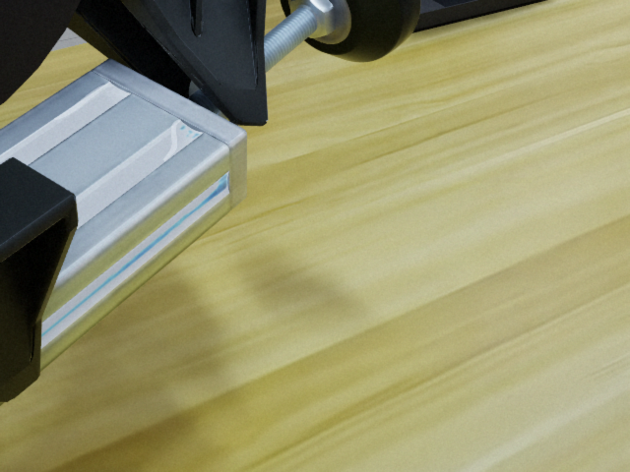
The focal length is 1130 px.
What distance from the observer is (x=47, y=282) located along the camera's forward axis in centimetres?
27.1

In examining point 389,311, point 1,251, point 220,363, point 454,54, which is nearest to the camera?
point 1,251

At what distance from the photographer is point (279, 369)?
46.3cm

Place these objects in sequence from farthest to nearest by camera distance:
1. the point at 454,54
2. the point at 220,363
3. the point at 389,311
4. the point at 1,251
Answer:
the point at 454,54 → the point at 389,311 → the point at 220,363 → the point at 1,251

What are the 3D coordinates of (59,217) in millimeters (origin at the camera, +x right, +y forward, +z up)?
(-56, 246, 4)

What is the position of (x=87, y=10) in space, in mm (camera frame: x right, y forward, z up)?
(-76, 376, 75)

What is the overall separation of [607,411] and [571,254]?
11.2cm

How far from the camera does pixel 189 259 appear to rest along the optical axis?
0.527m

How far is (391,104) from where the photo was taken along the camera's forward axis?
2.191 feet

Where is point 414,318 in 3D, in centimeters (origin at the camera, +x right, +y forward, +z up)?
(4.4, 49.5, -3.6)

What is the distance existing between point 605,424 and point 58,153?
0.240 meters

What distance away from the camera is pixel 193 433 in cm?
43.0

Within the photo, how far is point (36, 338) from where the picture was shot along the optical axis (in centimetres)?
29.3

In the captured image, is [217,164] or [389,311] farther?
[389,311]

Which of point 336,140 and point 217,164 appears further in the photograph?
point 336,140

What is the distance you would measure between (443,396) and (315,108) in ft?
0.836

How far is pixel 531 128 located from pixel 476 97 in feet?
0.150

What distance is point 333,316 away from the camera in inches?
19.46

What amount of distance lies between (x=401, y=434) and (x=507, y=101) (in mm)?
301

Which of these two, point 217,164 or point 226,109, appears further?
point 226,109

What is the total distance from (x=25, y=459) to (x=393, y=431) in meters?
0.139

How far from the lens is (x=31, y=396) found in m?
0.444

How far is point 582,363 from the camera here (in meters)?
0.473
